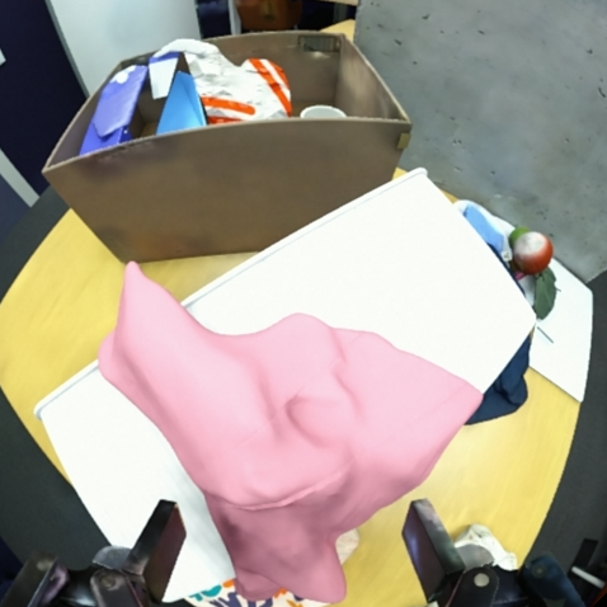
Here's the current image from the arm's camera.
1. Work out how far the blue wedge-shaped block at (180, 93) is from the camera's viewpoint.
33.6 cm
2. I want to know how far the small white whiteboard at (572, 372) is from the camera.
43.9 cm
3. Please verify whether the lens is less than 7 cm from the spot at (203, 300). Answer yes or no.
no
